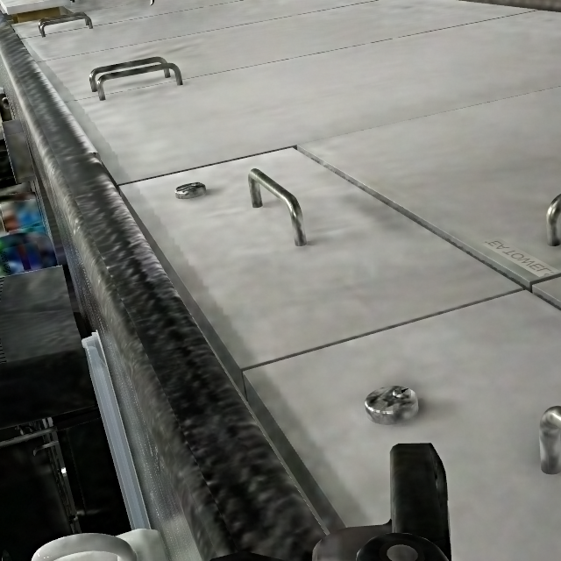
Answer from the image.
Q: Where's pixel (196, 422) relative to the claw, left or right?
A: Left
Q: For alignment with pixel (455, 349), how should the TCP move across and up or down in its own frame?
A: 1 cm right, then 6 cm down
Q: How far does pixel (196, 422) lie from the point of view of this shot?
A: 40 cm
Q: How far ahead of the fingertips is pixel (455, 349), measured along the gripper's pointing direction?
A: 28 cm
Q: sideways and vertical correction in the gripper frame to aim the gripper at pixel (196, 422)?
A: 10 cm left, then 7 cm down
